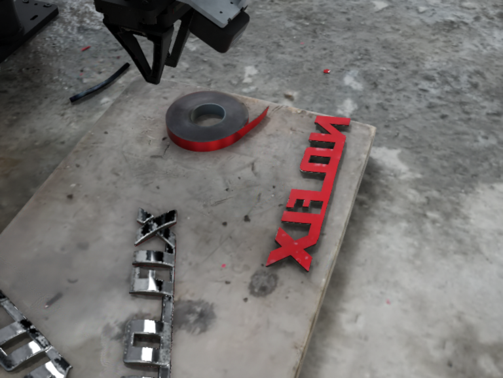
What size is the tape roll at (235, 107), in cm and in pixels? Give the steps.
Real size ≈ 10.1 cm
Opposite edges: (165, 121), (260, 121)
Apparent size = 260 − 165 = 95 px
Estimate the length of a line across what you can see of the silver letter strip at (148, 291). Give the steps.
Real size ≈ 3.7 cm
Opposite edges: (129, 291), (174, 293)
Apparent size = √((174 − 129)² + (293 − 291)²) = 45 px
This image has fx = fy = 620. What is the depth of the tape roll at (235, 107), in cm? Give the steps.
Depth = focal length × real size / apparent size = 620 × 10.1 / 95 = 65.9 cm
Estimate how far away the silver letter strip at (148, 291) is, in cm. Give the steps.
Depth = focal length × real size / apparent size = 620 × 3.7 / 45 = 51.0 cm
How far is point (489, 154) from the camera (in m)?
0.707
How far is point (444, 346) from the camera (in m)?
0.525
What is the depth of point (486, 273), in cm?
58.2
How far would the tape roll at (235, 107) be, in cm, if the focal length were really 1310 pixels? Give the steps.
Depth = focal length × real size / apparent size = 1310 × 10.1 / 95 = 139.3 cm
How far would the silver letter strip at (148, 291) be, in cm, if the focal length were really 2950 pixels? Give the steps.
Depth = focal length × real size / apparent size = 2950 × 3.7 / 45 = 242.6 cm
